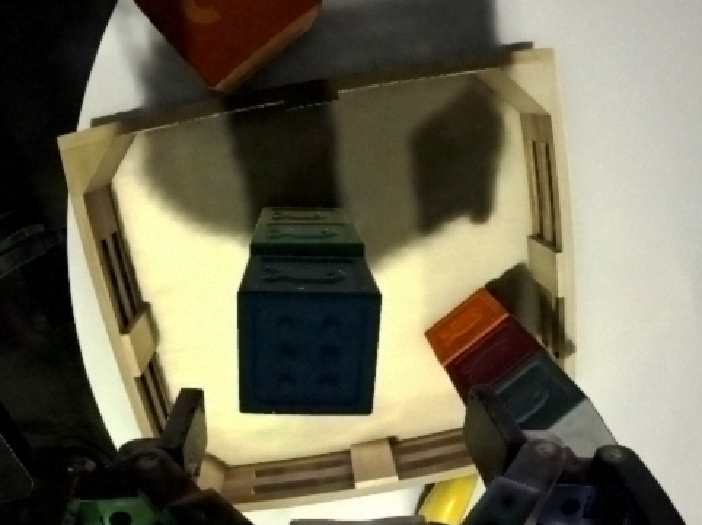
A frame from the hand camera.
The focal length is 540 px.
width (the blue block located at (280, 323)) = 2.1 inches
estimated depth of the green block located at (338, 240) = 10.2 inches
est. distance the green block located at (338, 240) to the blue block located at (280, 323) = 2.8 inches
